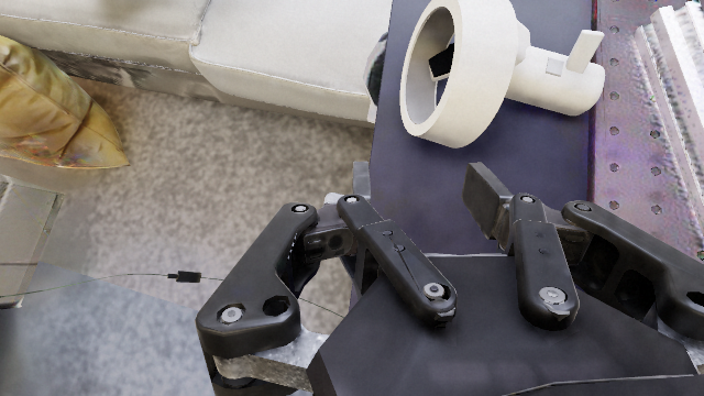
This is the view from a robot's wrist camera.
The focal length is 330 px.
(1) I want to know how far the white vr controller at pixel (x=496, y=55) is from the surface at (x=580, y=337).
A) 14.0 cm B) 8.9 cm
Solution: A
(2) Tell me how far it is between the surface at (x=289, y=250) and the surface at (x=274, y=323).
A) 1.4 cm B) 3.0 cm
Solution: B
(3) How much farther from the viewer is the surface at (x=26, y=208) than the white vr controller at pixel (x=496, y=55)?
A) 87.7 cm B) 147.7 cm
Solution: A
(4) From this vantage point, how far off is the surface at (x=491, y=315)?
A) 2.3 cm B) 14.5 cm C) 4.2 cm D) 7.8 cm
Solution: D
